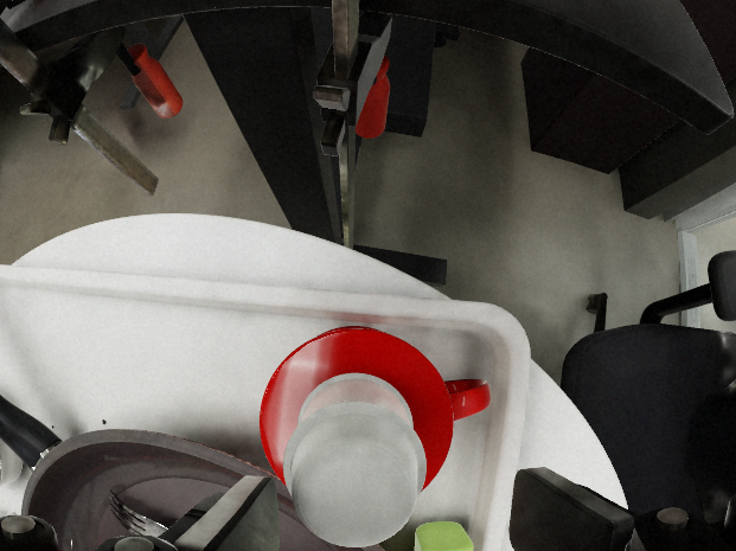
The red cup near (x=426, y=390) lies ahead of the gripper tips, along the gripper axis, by 6 cm.
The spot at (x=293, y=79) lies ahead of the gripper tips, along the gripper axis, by 14 cm.
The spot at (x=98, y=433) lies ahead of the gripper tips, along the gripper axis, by 8 cm.
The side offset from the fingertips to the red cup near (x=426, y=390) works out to 2 cm right.
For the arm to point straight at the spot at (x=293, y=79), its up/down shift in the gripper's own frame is 25 cm up.
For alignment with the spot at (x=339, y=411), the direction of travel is left.
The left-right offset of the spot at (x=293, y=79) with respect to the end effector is 6 cm left.
